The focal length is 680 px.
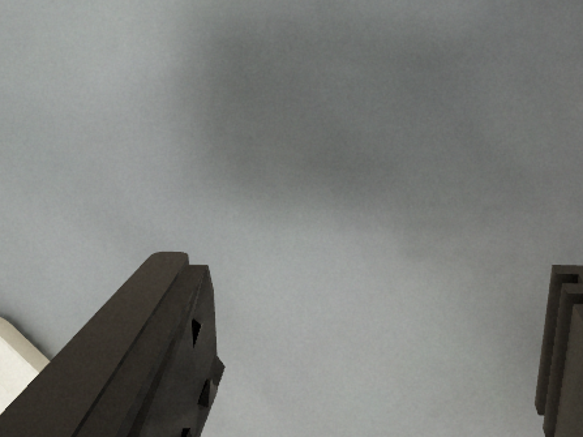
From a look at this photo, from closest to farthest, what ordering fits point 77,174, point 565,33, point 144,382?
1. point 144,382
2. point 565,33
3. point 77,174

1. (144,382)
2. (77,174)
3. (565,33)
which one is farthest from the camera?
(77,174)

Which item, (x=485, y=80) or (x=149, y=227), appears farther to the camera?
(x=149, y=227)

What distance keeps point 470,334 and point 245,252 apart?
0.058 meters

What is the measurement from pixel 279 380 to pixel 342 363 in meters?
0.017

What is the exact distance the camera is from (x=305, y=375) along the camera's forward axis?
0.570 feet

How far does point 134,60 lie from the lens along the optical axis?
0.496 ft

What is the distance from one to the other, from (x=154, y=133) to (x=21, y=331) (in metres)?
0.065

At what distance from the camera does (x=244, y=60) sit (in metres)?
0.148

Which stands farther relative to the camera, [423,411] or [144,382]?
[423,411]

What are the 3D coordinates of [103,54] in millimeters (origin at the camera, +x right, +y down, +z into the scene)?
(-39, -35, 152)

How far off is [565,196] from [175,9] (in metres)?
0.093

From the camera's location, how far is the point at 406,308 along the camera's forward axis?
16.3 centimetres

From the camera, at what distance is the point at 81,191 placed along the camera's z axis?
16.4 cm

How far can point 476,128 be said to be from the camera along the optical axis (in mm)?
145

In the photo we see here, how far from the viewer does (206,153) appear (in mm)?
156

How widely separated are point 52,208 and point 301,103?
6.4 cm

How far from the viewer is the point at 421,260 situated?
0.158 metres

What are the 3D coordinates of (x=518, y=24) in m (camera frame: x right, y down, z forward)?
(0.046, -0.040, 0.137)

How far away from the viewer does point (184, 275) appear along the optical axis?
0.065 metres

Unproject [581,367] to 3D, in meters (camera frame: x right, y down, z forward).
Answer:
(0.023, 0.012, 0.053)

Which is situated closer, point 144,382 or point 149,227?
point 144,382

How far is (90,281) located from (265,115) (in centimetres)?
6.1
